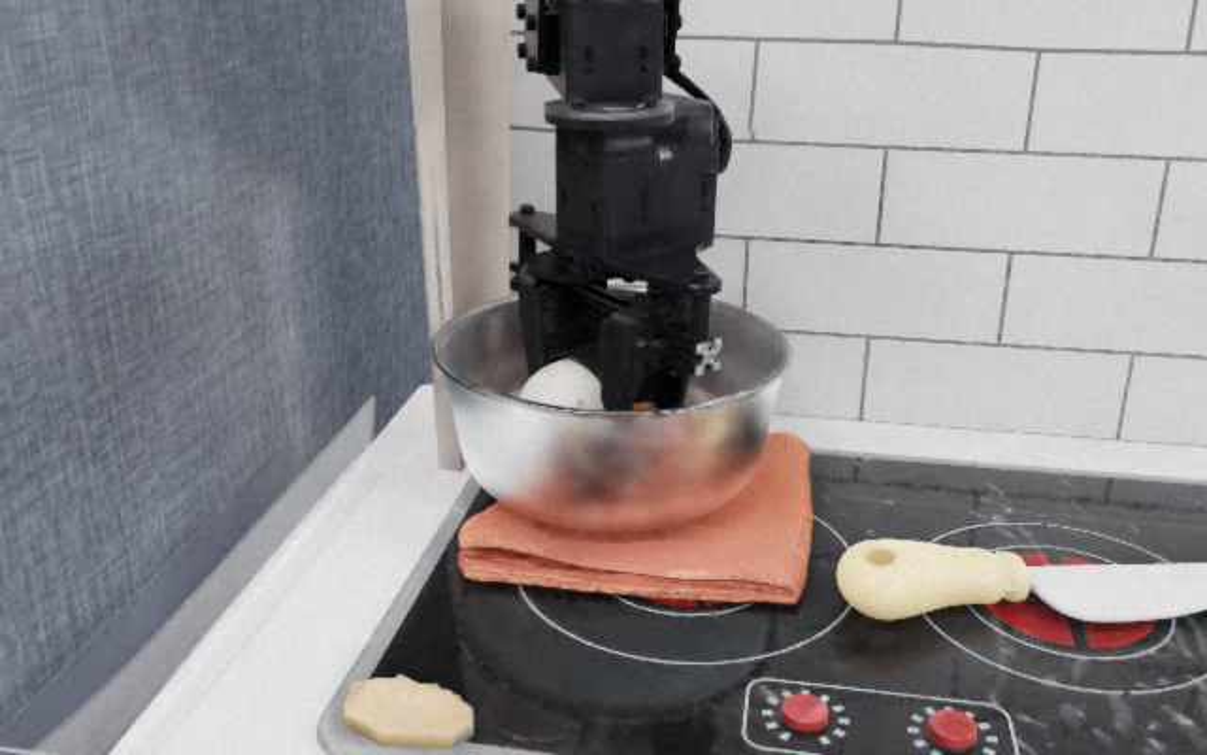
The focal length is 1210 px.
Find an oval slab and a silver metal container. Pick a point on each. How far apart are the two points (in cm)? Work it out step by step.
Oval slab: pixel (444, 725), depth ≈ 30.0 cm
Silver metal container: pixel (583, 482), depth ≈ 36.4 cm
Difference across the image ≈ 6.4 cm
Depth difference = 36.4 − 30.0 = 6.4 cm
Total distance = √(difference across the image² + depth difference²) = √(6.4² + 6.4²) = 9.1 cm
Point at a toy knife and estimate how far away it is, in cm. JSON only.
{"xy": [877, 570], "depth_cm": 34.2}
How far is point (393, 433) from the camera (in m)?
0.48
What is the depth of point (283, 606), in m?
0.36
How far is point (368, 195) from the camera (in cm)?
67.3
